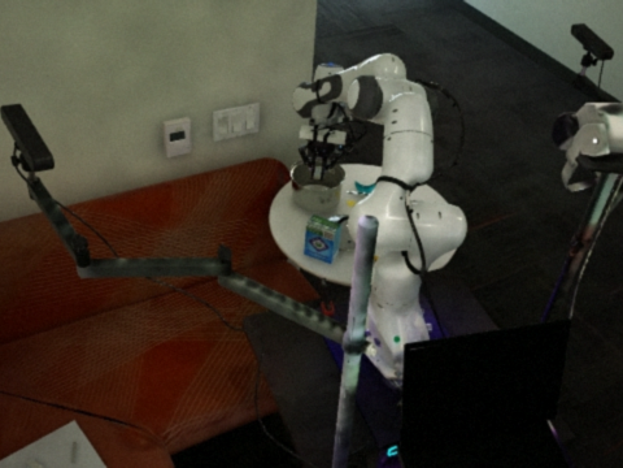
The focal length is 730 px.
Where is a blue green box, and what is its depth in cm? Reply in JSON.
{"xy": [321, 245], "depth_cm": 213.4}
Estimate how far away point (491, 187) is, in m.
3.800
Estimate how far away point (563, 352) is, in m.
1.458
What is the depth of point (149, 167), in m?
2.303
